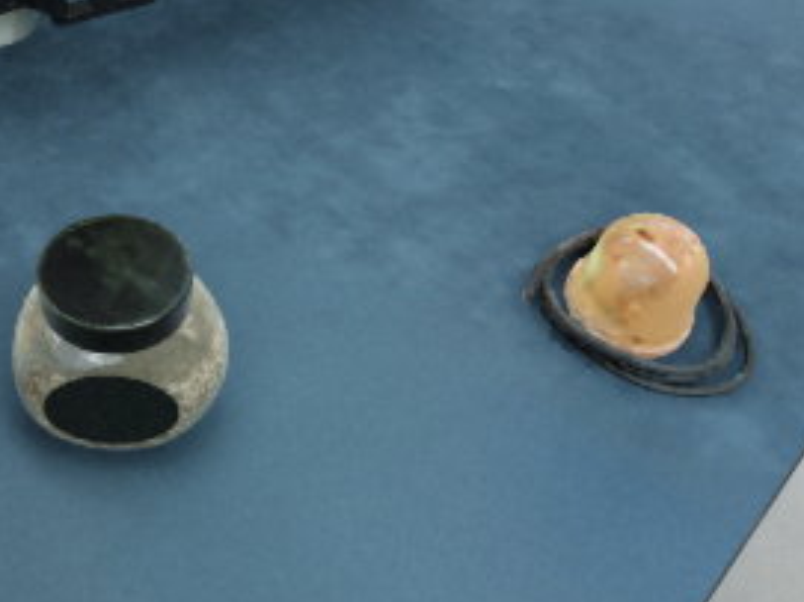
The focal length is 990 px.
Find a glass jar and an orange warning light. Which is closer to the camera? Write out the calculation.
Glass jar: at (164, 375), depth: about 42.4 cm
Orange warning light: at (663, 271), depth: about 53.4 cm
Depths: 42.4 < 53.4
Answer: glass jar
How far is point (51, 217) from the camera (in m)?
0.556
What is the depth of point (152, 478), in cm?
47.0
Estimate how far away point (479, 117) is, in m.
0.675
